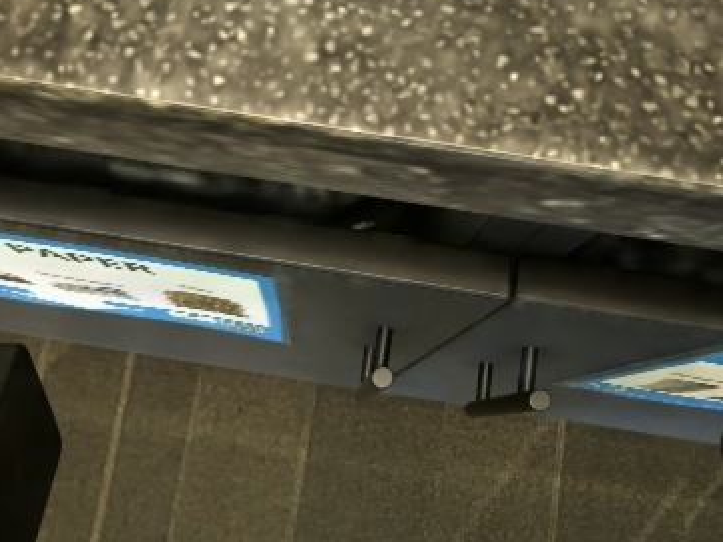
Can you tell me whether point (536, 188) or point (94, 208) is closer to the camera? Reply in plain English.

Point (536, 188) is closer.

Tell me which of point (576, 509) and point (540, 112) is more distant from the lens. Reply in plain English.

Point (576, 509), I'd say.

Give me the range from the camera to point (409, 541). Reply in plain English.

96.0 centimetres.

